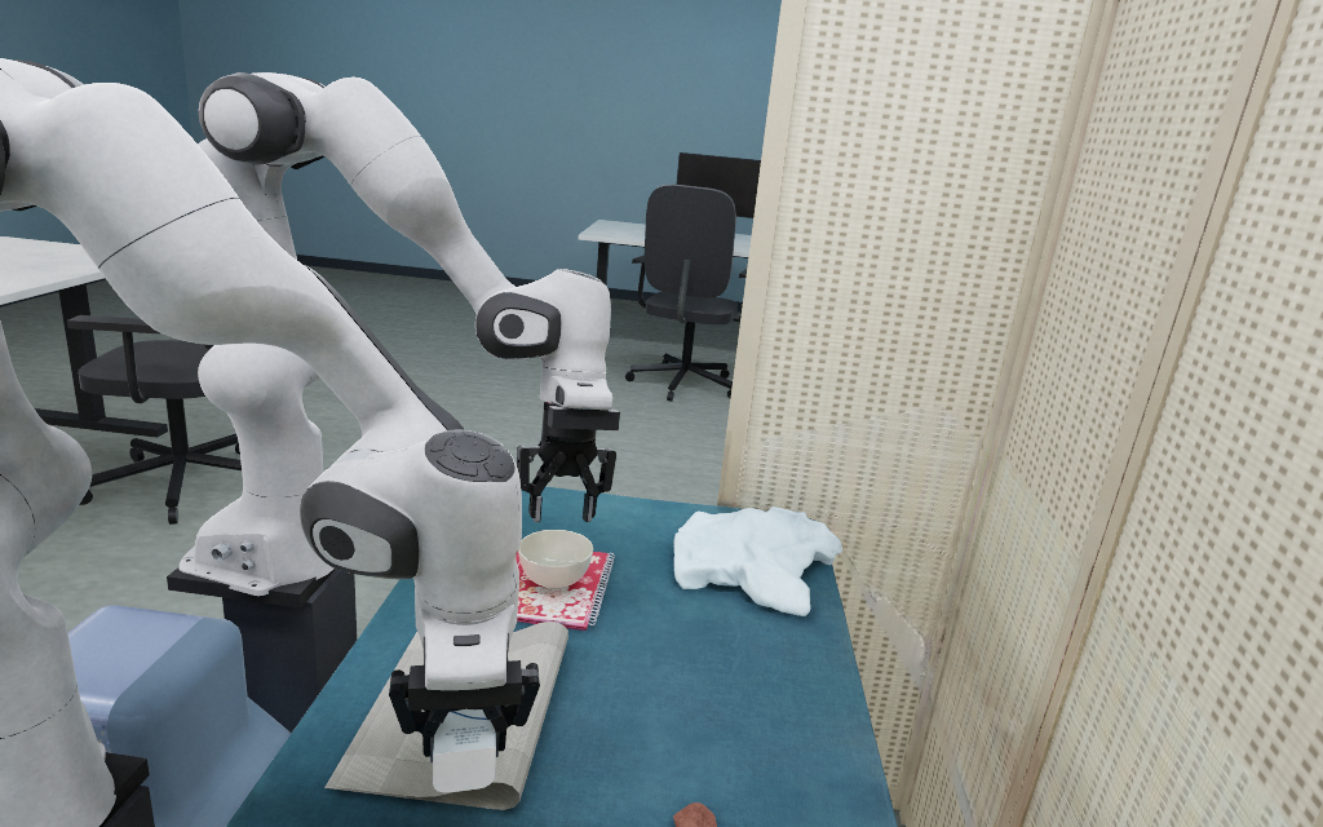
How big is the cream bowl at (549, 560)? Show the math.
Real size: about 11.0 cm
Opposite edges: (519, 559), (591, 559)
Size in pixels = 591 - 519 = 72 px
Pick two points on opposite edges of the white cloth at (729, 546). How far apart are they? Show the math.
Real size: about 23.4 cm
Opposite edges: (675, 534), (808, 565)
Size in pixels = sqrt((808 - 675)^2 + (565 - 534)^2) = 137 px
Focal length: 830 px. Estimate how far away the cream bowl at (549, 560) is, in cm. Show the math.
Distance from the camera = focal length * real size / size in pixels = 830 * 11.0 / 72 = 126.8 cm
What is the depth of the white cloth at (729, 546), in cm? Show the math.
Distance from the camera = focal length * real size / size in pixels = 830 * 23.4 / 137 = 141.8 cm
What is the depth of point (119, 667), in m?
1.018
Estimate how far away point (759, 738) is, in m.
1.046
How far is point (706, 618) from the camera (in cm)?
128.4
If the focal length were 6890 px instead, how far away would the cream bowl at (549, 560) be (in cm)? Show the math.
Distance from the camera = focal length * real size / size in pixels = 6890 * 11.0 / 72 = 1052.6 cm
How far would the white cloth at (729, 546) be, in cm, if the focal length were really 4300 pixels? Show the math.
Distance from the camera = focal length * real size / size in pixels = 4300 * 23.4 / 137 = 734.5 cm
